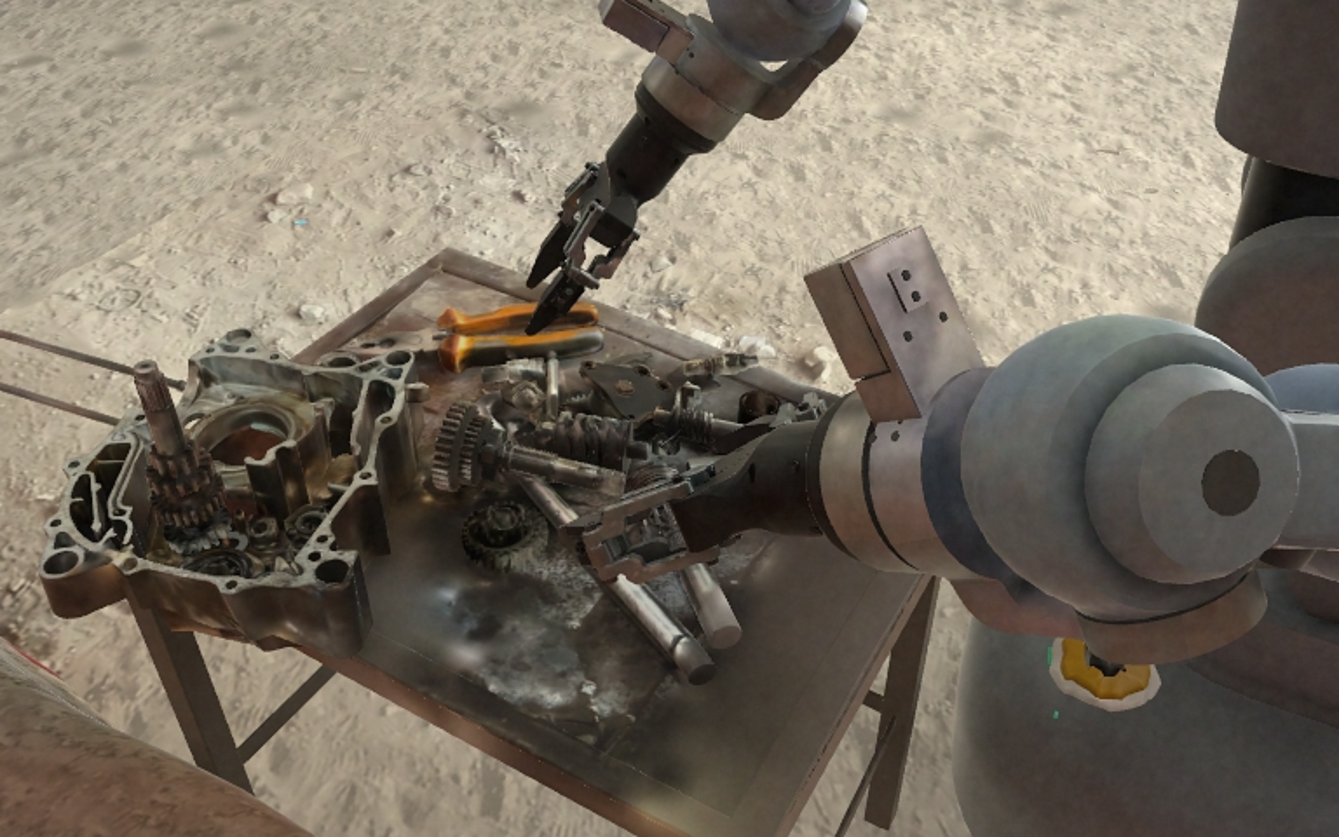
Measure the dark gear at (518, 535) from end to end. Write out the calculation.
Physical size ~ 5.6 cm
Opposite edges: (462, 535), (549, 535)
Apparent size = 549 - 462 = 87 px
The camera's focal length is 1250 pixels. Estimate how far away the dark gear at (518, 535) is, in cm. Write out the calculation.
Distance from the camera = focal length * physical size / apparent size = 1250 * 5.6 / 87 = 80.5 cm
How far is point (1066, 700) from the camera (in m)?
0.97
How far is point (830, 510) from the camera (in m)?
0.46
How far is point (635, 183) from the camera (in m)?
0.89
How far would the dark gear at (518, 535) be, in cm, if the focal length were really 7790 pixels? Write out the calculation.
Distance from the camera = focal length * physical size / apparent size = 7790 * 5.6 / 87 = 501.4 cm
